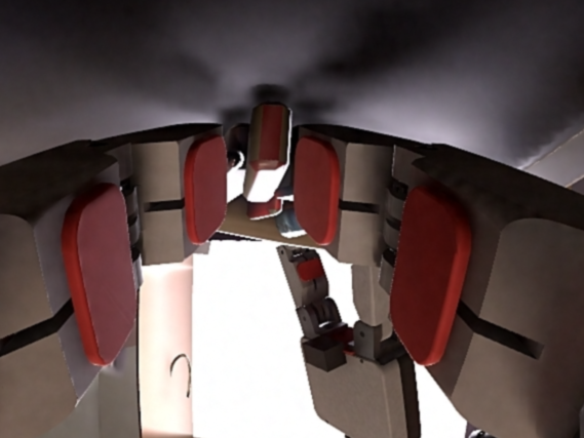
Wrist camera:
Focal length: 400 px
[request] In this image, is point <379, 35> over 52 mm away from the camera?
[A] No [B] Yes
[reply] B
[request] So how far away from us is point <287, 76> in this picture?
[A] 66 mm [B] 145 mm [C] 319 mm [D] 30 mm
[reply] B
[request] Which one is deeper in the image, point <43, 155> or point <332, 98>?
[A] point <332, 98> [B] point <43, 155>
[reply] A
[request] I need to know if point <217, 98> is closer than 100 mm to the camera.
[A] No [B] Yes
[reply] A
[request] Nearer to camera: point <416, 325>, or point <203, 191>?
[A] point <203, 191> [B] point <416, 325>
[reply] B
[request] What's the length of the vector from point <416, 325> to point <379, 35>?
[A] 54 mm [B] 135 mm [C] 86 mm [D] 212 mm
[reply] C
